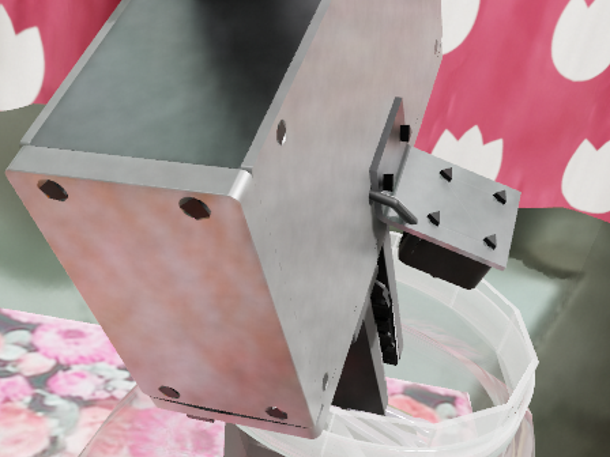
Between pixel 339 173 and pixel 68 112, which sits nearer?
pixel 68 112

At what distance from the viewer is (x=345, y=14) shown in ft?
0.556

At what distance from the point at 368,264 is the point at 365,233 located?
0.034 feet

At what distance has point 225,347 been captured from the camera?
0.169 metres

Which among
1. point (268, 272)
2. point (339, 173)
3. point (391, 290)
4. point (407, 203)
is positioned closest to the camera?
point (268, 272)

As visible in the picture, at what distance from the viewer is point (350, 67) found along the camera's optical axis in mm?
178

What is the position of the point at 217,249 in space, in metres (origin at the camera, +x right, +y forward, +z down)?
(-0.015, 0.143, 0.004)

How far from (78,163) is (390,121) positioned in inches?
3.70

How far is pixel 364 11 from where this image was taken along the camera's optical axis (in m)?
0.182

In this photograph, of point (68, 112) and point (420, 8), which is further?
point (420, 8)

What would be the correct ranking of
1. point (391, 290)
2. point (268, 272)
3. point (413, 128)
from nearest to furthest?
point (268, 272) → point (413, 128) → point (391, 290)

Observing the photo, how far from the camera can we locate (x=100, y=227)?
0.149m

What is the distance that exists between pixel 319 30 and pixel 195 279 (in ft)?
0.168

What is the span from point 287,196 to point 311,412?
0.055 metres

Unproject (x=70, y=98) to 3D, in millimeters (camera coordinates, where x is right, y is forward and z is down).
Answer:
(-42, 153, -23)

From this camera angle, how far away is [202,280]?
0.499ft

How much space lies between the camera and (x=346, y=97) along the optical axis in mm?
177

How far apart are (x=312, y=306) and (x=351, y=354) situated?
0.320 feet

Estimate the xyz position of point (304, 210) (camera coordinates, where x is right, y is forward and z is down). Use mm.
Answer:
(0, 160, -3)

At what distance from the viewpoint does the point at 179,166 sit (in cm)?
13.7

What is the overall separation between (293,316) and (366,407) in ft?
0.466

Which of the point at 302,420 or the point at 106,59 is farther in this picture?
the point at 302,420

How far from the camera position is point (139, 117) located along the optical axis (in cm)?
14.7
